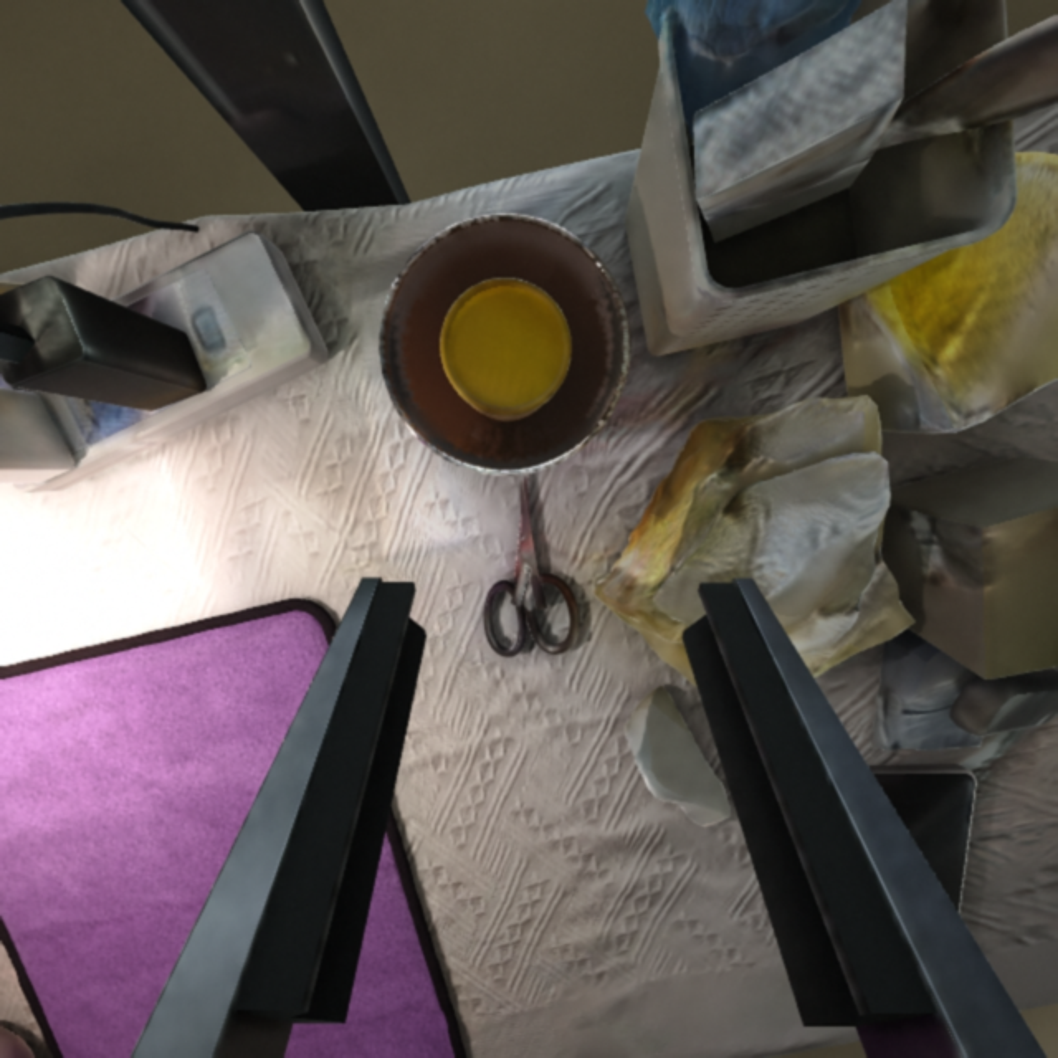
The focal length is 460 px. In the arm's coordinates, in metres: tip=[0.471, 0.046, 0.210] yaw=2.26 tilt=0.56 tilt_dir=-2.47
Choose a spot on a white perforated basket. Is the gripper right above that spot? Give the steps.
White perforated basket: at (906, 184)
Where the gripper would land: (536, 516)
Offset right in the picture ≈ 0.142 m
Offset up in the picture ≈ 0.139 m
Picture right, in the arm's axes = (cos(yaw), sin(yaw)) = (cos(2.26), sin(2.26)) = (-0.636, 0.772)
Picture up, in the arm's axes = (-sin(yaw), cos(yaw)) = (-0.772, -0.636)
Move = offset right * picture right + offset up * picture up = 0.142 * (-0.636, 0.772) + 0.139 * (-0.772, -0.636) = (-0.198, 0.021) m
Target = tip + move = (0.471, 0.046) + (-0.198, 0.021) = (0.273, 0.067) m
Distance to move = sqrt((-0.198)^2 + 0.021^2) = 0.199 m
Lined up (within 0.02 m)? 0.199 >= 0.02, so no
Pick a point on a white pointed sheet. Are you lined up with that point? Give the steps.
White pointed sheet: at (675, 751)
Where the gripper would land: (536, 516)
Offset right in the picture ≈ 0.082 m
Offset up in the picture ≈ -0.139 m
Picture right, in the arm's axes = (cos(yaw), sin(yaw)) = (cos(2.26), sin(2.26)) = (-0.636, 0.772)
Picture up, in the arm's axes = (-sin(yaw), cos(yaw)) = (-0.772, -0.636)
Move = offset right * picture right + offset up * picture up = 0.082 * (-0.636, 0.772) + (-0.139) * (-0.772, -0.636) = (0.055, 0.152) m
Target = tip + move = (0.471, 0.046) + (0.055, 0.152) = (0.526, 0.198) m
Distance to move = sqrt(0.055^2 + 0.152^2) = 0.162 m
Lined up (within 0.02 m)? 0.162 >= 0.02, so no
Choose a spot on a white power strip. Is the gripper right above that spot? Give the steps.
White power strip: at (233, 323)
Where the gripper would land: (536, 516)
Offset right in the picture ≈ -0.165 m
Offset up in the picture ≈ 0.109 m
Picture right, in the arm's axes = (cos(yaw), sin(yaw)) = (cos(2.26), sin(2.26)) = (-0.636, 0.772)
Picture up, in the arm's axes = (-sin(yaw), cos(yaw)) = (-0.772, -0.636)
Move = offset right * picture right + offset up * picture up = -0.165 * (-0.636, 0.772) + 0.109 * (-0.772, -0.636) = (0.021, -0.197) m
Target = tip + move = (0.471, 0.046) + (0.021, -0.197) = (0.492, -0.151) m
Distance to move = sqrt(0.021^2 + (-0.197)^2) = 0.198 m
Lined up (within 0.02 m)? 0.198 >= 0.02, so no
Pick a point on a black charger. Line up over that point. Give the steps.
Black charger: at (111, 361)
Where the gripper would land: (536, 516)
Offset right in the picture ≈ -0.184 m
Offset up in the picture ≈ 0.076 m
Picture right, in the arm's axes = (cos(yaw), sin(yaw)) = (cos(2.26), sin(2.26)) = (-0.636, 0.772)
Picture up, in the arm's axes = (-sin(yaw), cos(yaw)) = (-0.772, -0.636)
Move = offset right * picture right + offset up * picture up = -0.184 * (-0.636, 0.772) + 0.076 * (-0.772, -0.636) = (0.058, -0.190) m
Target = tip + move = (0.471, 0.046) + (0.058, -0.190) = (0.529, -0.144) m
Distance to move = sqrt(0.058^2 + (-0.190)^2) = 0.199 m
Lined up before the move (within 0.02 m)? 0.199 >= 0.02, so no
